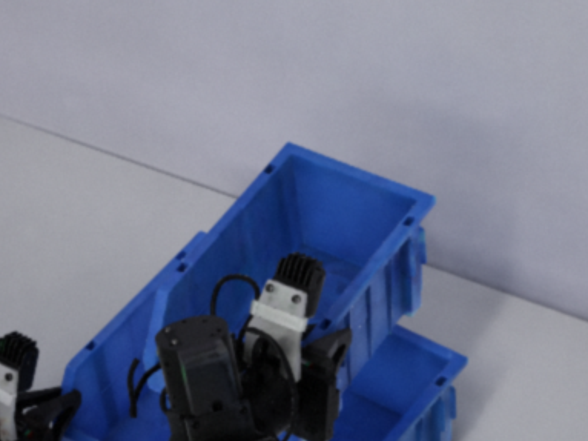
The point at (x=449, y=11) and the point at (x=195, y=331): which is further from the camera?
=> The point at (x=449, y=11).
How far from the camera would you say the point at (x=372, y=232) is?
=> 2.19 metres.
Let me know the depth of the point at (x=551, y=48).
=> 2.19 metres.
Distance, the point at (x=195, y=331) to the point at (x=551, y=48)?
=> 0.49 metres.
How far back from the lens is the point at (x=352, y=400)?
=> 2.36 metres.
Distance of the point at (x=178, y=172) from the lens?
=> 2.58 metres.
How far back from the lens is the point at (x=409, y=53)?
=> 2.29 metres.
